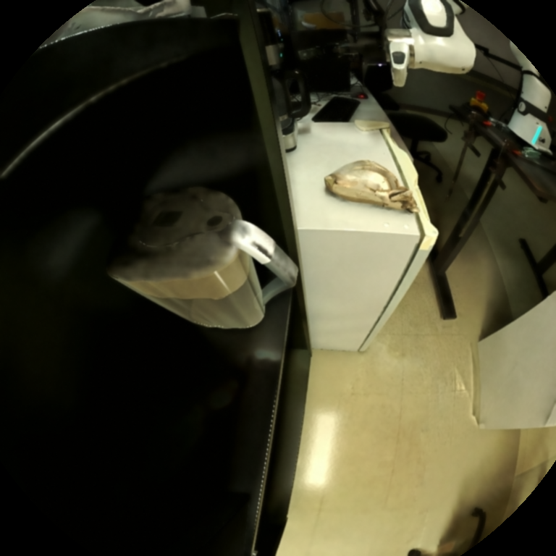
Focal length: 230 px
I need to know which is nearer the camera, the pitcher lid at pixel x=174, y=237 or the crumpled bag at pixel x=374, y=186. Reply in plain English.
When the pitcher lid at pixel x=174, y=237 and the crumpled bag at pixel x=374, y=186 are compared by distance to the camera, the closer is the pitcher lid.
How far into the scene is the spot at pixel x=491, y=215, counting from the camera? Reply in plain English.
The z-distance from the camera to the spot at pixel x=491, y=215 is 50.4 inches.
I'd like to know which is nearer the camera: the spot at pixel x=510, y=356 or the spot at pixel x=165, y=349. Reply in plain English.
When the spot at pixel x=510, y=356 and the spot at pixel x=165, y=349 are compared by distance to the camera, the closer is the spot at pixel x=165, y=349.
